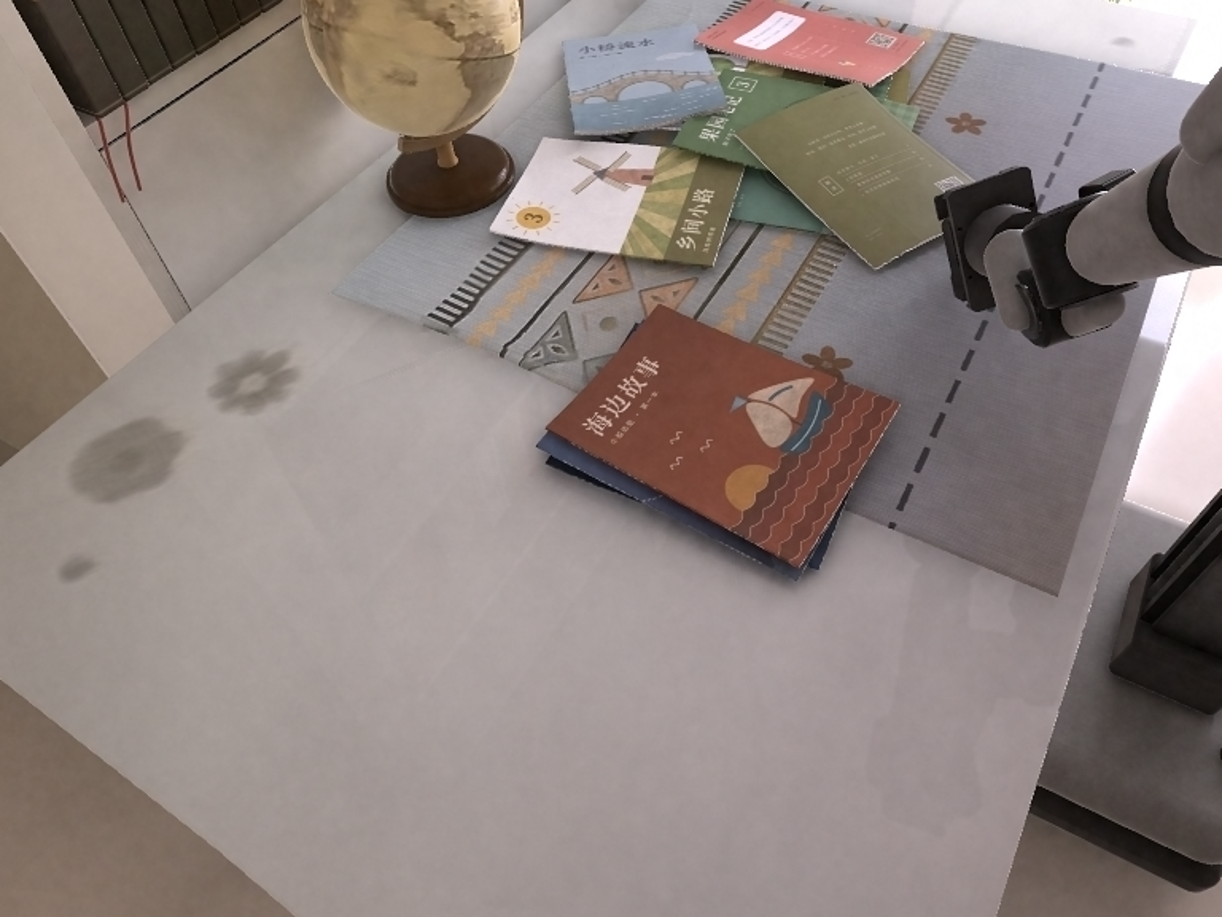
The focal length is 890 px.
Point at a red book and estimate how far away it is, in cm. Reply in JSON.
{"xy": [766, 446], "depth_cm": 68.8}
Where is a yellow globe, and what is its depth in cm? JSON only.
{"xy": [467, 56], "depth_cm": 76.7}
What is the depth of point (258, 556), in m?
0.673
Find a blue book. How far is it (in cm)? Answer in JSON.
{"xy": [556, 446], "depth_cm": 69.7}
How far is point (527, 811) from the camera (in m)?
0.550
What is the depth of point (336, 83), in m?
0.790
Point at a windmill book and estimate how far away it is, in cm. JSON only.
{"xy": [677, 183], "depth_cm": 90.7}
